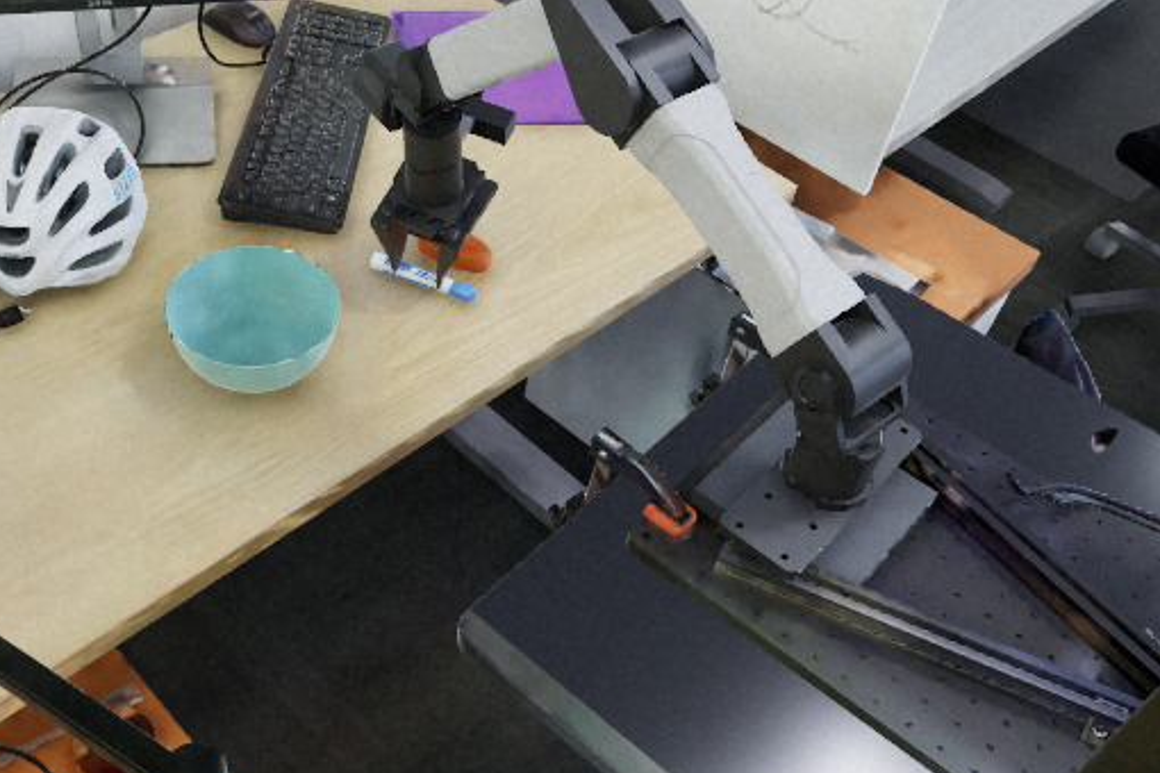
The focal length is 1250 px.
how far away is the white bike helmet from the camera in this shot 124 centimetres.
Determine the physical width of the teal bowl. 17 centimetres.
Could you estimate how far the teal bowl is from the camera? 129 centimetres.
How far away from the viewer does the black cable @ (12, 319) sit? 126 centimetres.
